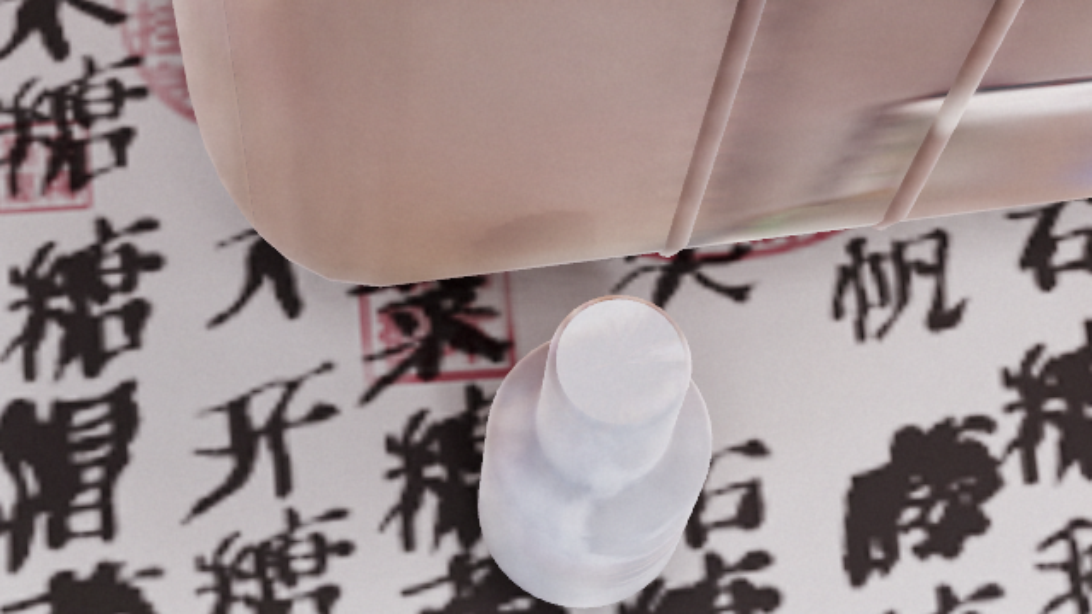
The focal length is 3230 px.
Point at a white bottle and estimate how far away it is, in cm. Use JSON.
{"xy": [599, 425], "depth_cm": 39.7}
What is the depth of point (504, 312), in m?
0.492
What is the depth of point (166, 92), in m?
0.499
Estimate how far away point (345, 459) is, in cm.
48.5
